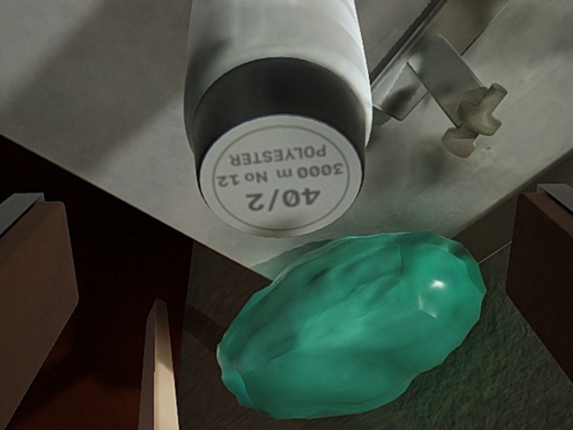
Query: Kindly provide the distance between point x=295, y=362 and point x=260, y=210. Give it in millimetres. Format: JSON
Result: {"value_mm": 172}
Query: Which is nearer to the camera, would you say: the white thread cone near x=280, y=73 or point x=295, y=362? Format: JSON
Result: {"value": "white thread cone near x=280, y=73"}
Query: Point x=561, y=235 is how far from the white thread cone near x=280, y=73? Give it in millimetres. Format: JSON
Result: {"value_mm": 58}
